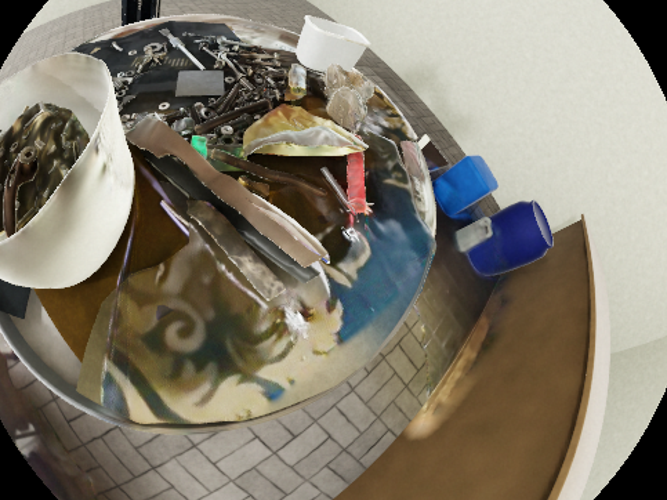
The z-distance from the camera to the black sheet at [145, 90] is 0.196 m.
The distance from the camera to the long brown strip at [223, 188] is 0.162 m.
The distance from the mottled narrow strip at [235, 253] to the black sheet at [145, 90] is 0.240 m.
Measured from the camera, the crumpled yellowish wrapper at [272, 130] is 0.226 m away.
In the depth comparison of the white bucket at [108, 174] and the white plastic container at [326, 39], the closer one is the white bucket.
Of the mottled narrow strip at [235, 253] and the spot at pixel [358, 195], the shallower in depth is the mottled narrow strip at [235, 253].
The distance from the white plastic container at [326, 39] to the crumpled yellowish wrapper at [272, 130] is 0.188 m.
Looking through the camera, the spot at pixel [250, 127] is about 0.220 m away.
